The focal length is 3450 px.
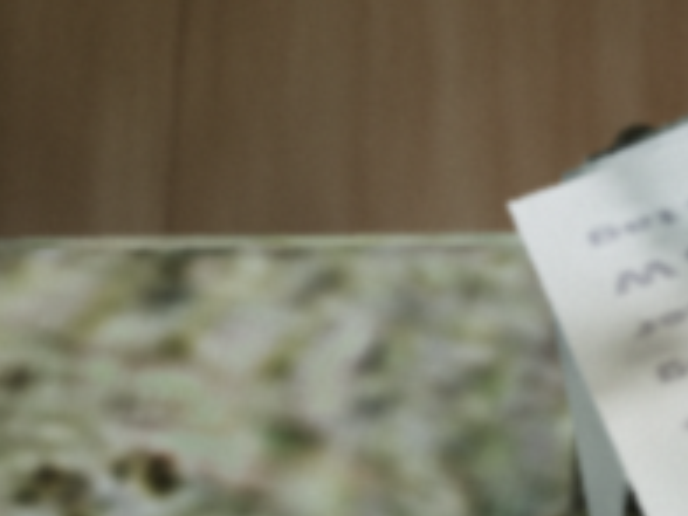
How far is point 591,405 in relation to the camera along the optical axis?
0.313 m

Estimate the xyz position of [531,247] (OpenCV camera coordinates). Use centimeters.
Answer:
(1.8, -0.1, 32.9)

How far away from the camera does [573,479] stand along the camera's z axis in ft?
1.129

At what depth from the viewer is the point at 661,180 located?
1.095 ft

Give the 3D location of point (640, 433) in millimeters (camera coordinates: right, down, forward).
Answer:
(26, 16, 309)

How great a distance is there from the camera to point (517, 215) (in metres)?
0.332

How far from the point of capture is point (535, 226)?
0.331 m

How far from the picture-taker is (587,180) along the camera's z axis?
0.335 metres

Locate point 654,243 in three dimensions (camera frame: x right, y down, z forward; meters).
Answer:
(0.029, -0.001, 0.327)

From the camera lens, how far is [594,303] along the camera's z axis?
0.322 metres

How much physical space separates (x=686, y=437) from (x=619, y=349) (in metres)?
0.013

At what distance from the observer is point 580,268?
1.068 ft

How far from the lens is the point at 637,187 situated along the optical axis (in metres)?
0.333
